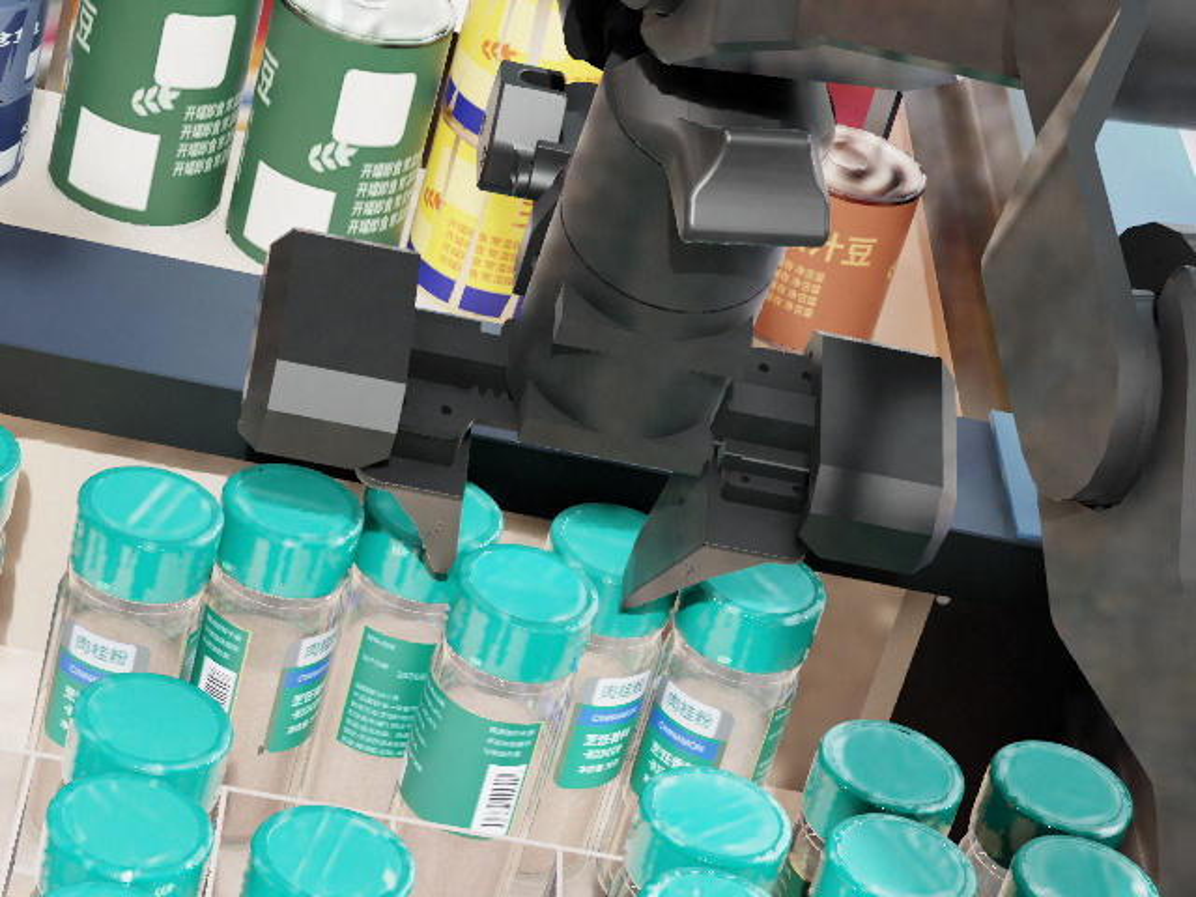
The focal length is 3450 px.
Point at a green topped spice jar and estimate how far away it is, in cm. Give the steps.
Location: (526, 671)
Endpoints: (457, 827), (540, 548)
Apparent size = √((540 − 457)² + (827 − 548)²) = 291 px
True size ≈ 8.4 cm
Depth = focal length × true size / apparent size = 3450 × 8.4 / 291 = 99.6 cm
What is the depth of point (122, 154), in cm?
133.9
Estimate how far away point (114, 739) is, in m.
0.868
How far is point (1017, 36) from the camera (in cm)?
61.4
